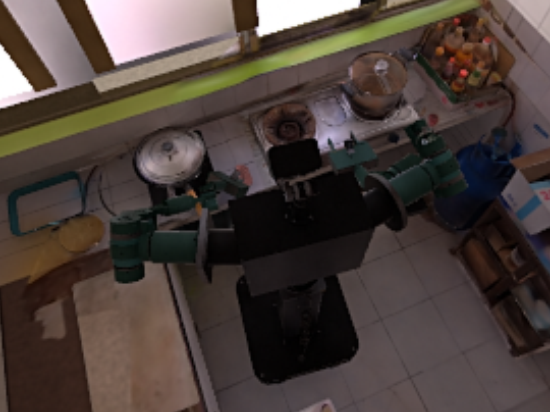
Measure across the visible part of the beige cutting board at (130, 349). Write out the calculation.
Physical size ≈ 34.7 cm
Opposite edges: (85, 362), (182, 336)
Size in the image = √((182 − 85)² + (362 − 336)²) = 100 px
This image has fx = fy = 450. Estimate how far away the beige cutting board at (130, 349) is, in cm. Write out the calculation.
Distance = focal length × physical size / size in the image = 450 × 34.7 / 100 = 156.2 cm
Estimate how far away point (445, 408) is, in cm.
215.8
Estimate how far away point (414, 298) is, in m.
2.422
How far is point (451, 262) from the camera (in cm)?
252.0
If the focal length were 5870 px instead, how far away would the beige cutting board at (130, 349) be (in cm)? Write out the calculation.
Distance = focal length × physical size / size in the image = 5870 × 34.7 / 100 = 2036.9 cm
